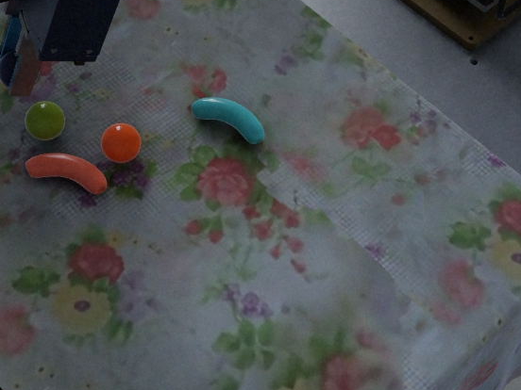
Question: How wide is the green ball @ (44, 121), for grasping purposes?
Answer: 3.3 cm

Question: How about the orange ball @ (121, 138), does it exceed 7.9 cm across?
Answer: no

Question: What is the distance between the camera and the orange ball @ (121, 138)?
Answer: 84.0 cm

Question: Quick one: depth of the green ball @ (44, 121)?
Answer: 84.9 cm

